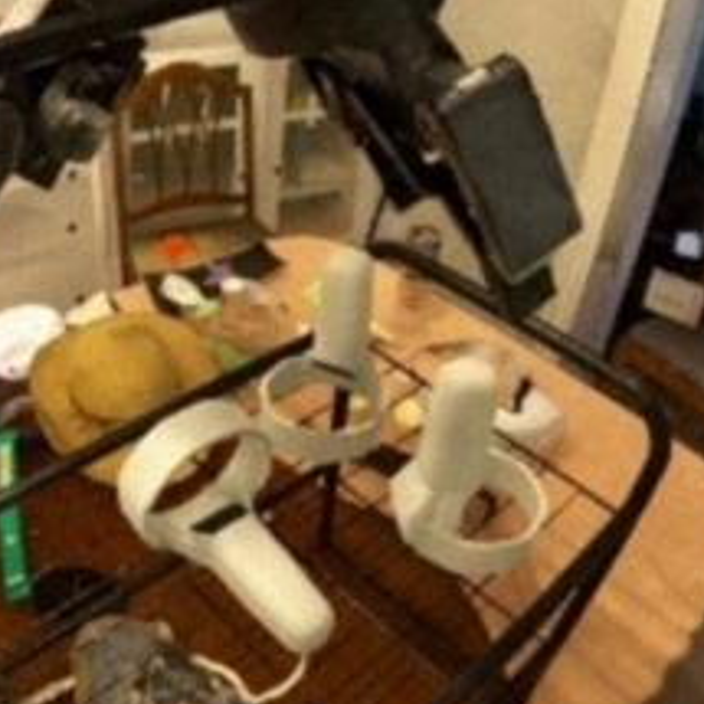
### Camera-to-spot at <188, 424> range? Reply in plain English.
Close to 36.0 centimeters.

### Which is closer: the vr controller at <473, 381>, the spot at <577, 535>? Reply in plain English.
The vr controller at <473, 381> sits closer.

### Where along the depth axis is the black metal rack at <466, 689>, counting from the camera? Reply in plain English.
Depth: 34.0 centimeters.

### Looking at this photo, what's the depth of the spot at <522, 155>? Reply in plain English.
Close to 17.5 centimeters.

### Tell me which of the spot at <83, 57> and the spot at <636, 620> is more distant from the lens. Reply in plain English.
That's the spot at <636, 620>.

